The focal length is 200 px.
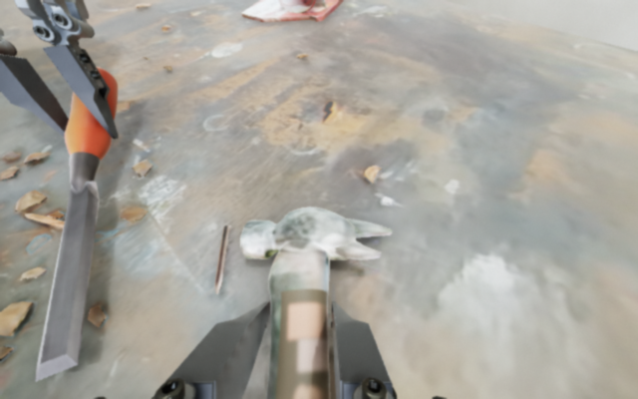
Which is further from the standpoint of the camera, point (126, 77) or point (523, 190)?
point (126, 77)

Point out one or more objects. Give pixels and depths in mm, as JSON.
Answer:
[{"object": "orange handled chisel", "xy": [84, 138], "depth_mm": 146}, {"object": "orange-brown wood chip", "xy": [130, 211], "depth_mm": 155}, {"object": "thin brown rod", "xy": [217, 280], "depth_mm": 130}]

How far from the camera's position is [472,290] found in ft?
0.429

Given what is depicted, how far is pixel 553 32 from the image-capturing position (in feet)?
1.088

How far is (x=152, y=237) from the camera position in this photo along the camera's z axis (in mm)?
147

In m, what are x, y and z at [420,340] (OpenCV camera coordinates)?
(0.058, 0.081, 0.117)

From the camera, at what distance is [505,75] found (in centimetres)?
26.4

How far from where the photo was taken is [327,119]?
216 millimetres

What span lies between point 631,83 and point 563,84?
0.088 metres

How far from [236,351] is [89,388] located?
114 mm

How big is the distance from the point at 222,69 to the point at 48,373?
0.302 metres

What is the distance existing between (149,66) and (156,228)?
25.0 centimetres

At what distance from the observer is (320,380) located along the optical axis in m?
0.078

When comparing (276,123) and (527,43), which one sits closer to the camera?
(276,123)

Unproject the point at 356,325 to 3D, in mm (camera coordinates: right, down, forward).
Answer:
(14, 46, 74)

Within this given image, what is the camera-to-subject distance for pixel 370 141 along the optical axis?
0.200 meters

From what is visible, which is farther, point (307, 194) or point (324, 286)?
point (307, 194)

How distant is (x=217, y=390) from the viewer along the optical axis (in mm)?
51
